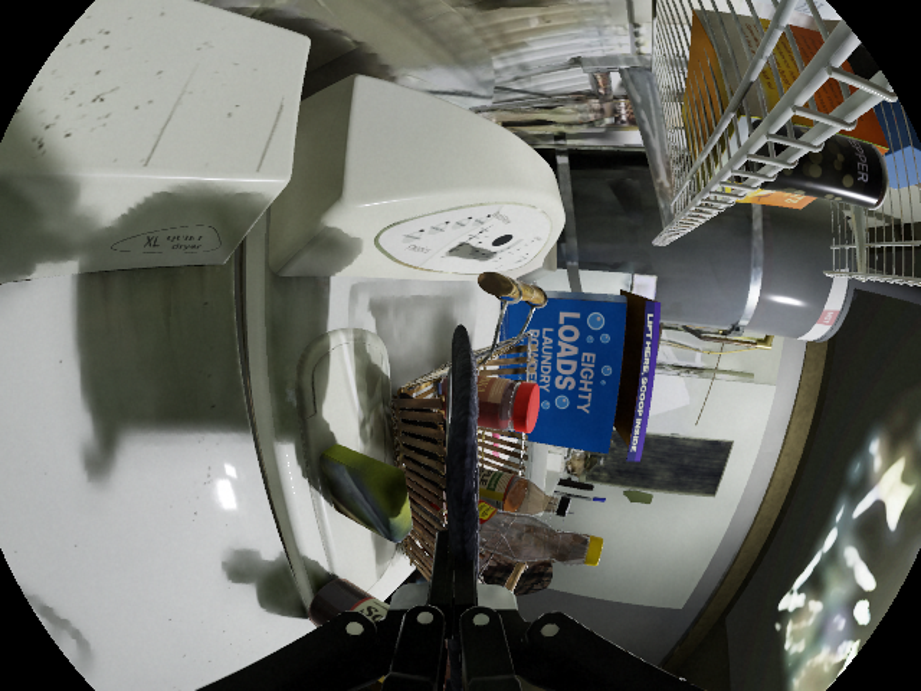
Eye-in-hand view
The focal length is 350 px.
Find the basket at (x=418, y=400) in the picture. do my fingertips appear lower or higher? lower
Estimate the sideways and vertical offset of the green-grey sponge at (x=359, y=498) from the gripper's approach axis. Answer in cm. 8.0cm left, 7.1cm down
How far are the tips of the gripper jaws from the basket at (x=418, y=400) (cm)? 20.5cm
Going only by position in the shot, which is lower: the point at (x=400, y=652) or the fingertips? the point at (x=400, y=652)
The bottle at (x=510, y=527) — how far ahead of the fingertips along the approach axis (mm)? 215mm
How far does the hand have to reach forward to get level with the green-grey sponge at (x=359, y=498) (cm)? 12.4cm
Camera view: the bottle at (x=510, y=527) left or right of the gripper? right
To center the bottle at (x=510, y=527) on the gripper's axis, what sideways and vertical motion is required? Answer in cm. 6.0cm right, 17.9cm down
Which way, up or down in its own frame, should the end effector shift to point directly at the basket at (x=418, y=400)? down
